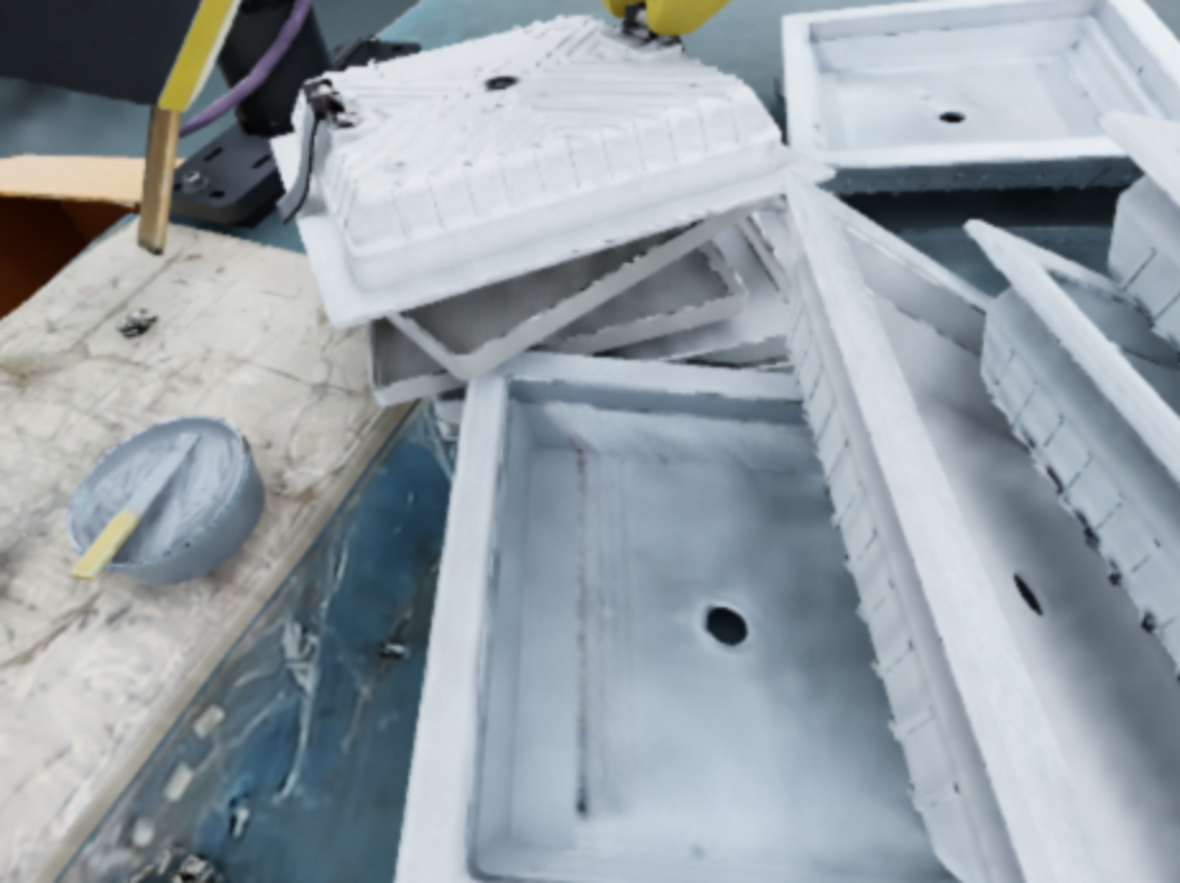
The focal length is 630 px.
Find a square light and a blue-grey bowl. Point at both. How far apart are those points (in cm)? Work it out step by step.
Square light: pixel (547, 190), depth ≈ 16.4 cm
Blue-grey bowl: pixel (180, 547), depth ≈ 18.8 cm
Offset across the image ≈ 14.4 cm
Depth offset = 18.8 − 16.4 = 2.4 cm
Distance = √(offset across the image² + depth offset²) = √(14.4² + 2.4²) = 14.6 cm
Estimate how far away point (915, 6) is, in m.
0.31
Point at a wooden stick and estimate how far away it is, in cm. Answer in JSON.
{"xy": [159, 144], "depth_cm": 12.2}
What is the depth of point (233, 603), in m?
0.20
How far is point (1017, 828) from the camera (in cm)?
6.4
